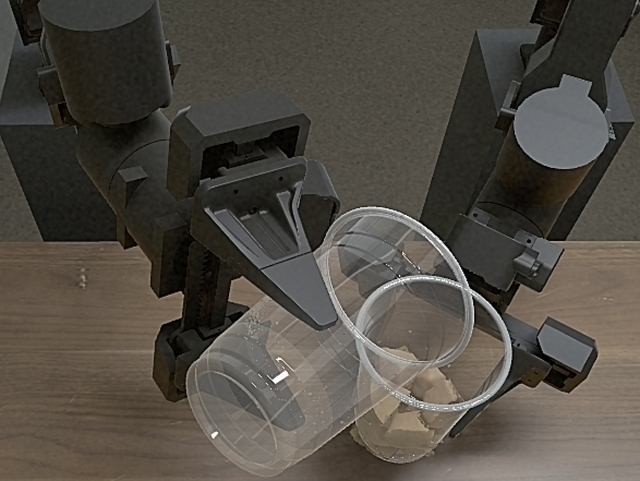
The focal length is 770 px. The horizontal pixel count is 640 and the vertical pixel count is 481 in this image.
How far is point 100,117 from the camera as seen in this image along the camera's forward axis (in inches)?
15.48

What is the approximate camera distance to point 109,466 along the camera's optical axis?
55.8 cm

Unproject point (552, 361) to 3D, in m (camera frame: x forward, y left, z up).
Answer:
(0.520, -0.156, -0.082)

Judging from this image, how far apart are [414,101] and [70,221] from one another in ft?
4.331

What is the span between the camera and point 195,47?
6.909 feet

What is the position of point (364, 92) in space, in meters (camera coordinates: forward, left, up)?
(2.048, -0.115, 0.386)

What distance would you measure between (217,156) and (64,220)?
1.901ft

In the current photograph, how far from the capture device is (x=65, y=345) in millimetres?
613

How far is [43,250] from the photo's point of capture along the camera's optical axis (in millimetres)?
664

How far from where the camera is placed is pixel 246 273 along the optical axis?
333mm

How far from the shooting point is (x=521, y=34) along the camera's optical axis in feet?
2.862

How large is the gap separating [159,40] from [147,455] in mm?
320

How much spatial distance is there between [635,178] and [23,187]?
1561 millimetres

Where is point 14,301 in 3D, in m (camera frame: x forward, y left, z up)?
(0.632, 0.257, -0.051)

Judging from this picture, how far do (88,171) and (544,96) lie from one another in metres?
0.282

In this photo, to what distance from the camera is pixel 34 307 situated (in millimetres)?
631

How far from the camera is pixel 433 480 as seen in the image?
0.570 m

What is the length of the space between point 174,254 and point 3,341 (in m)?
0.298
